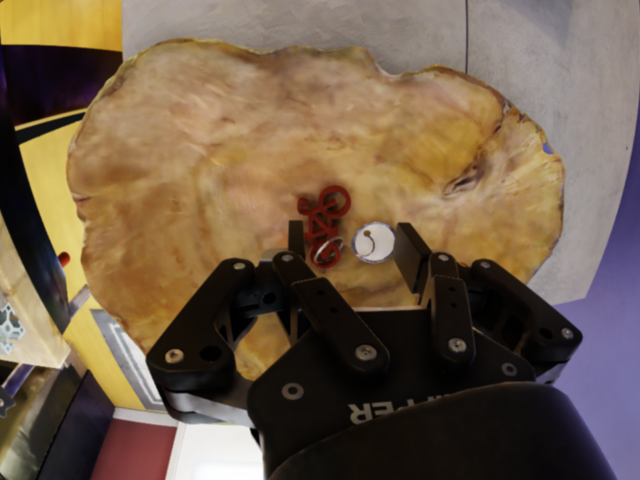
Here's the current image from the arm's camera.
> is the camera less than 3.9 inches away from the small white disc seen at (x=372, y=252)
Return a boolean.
false
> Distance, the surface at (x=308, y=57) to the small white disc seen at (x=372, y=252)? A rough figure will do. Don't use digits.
five inches
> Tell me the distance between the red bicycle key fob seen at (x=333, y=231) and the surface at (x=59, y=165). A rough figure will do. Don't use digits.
forty-six inches
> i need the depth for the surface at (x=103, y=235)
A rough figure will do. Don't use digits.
six inches
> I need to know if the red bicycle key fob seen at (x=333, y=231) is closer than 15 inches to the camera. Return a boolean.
true
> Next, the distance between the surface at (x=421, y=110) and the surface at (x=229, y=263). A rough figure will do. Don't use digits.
five inches
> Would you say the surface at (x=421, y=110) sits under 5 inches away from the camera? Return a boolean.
false
